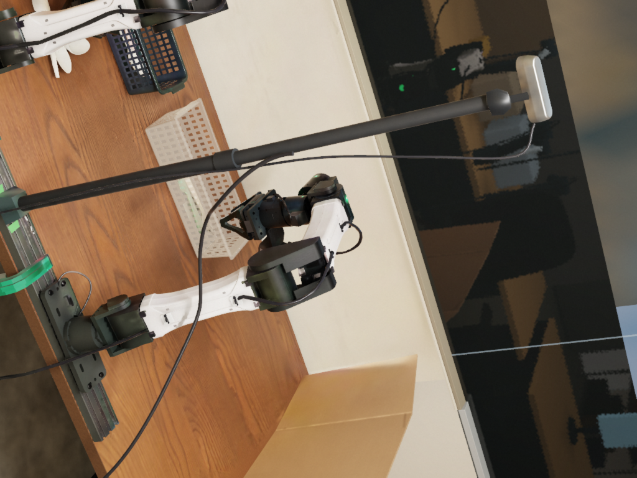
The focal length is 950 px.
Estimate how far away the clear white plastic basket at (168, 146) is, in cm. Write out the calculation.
Physical size ≈ 14.2 cm
Edges: (151, 147), (210, 124)
Size in the image = √((210 - 151)² + (147 - 124)²) = 63 px
Distance = focal length · physical size / size in the image = 950 · 14.2 / 63 = 214.1 cm
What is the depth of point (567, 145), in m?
2.057
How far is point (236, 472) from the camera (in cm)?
212.8
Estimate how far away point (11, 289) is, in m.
1.560
